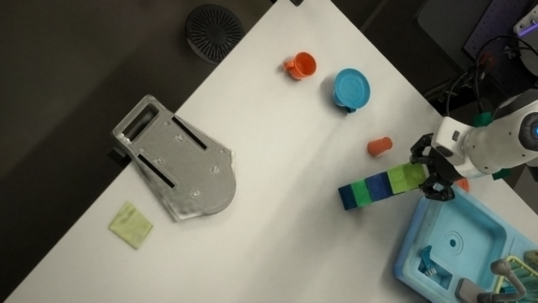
I'd like the distance from the camera to the yellow green dish rack located at (524, 266). [feet] -> That's 5.5 feet.
Tell me if the orange cup located at (305, 63) would slide into a 0.1 feet opening without touching the sides. (Y/N) -> N.
How long is the grey metal plate located at (194, 189) please (feet)? -> 0.9 feet.
